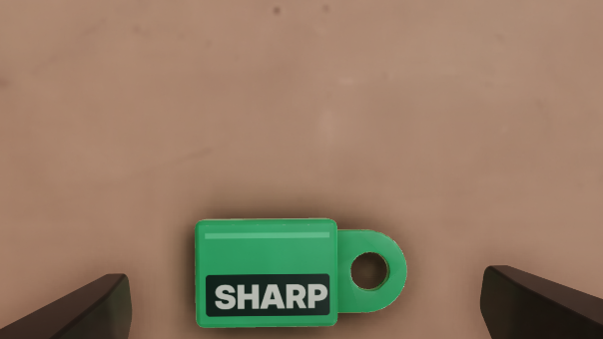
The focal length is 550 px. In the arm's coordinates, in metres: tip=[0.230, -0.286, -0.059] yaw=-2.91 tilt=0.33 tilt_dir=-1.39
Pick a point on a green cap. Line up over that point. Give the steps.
Green cap: at (257, 266)
Spot straight below the gripper: (299, 283)
Error right in the picture ≈ -0.010 m
Error up in the picture ≈ 0.004 m
Picture right, in the arm's axes = (cos(yaw), sin(yaw)) = (cos(-2.91), sin(-2.91)) = (-0.973, -0.230)
Picture up, in the arm's axes = (-sin(yaw), cos(yaw)) = (0.230, -0.973)
Move = error right × picture right + error up × picture up = -0.010 × (-0.973, -0.230) + 0.004 × (0.230, -0.973) = (0.011, -0.002) m
New position = tip + move = (0.230, -0.286) + (0.011, -0.002) = (0.241, -0.288) m
Distance to move = √(0.011² + (-0.002)²) = 0.011 m
Already lined up (within 0.02 m)? 0.011 < 0.02, so yes
